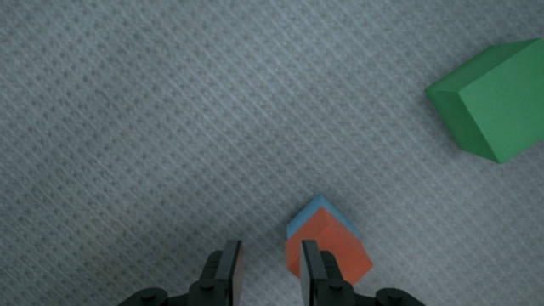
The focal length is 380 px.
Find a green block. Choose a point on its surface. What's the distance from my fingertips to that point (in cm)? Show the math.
Where the fingertips would meet: pixel (271, 266), depth ≈ 17.0 cm
Green block: pixel (468, 104), depth ≈ 21.7 cm
Forward = object depth − fingertip depth = 21.7 − 17.0 = 4.7 cm
Right of the fingertips ≈ 11.1 cm
Down from the fingertips ≈ -7.7 cm
Distance = √(forward² + right² + down²) = √(4.7² + 11.1² + (-7.7)²) = 14.3 cm
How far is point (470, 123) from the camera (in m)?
0.226
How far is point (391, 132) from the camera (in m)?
0.272
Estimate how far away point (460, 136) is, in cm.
25.6
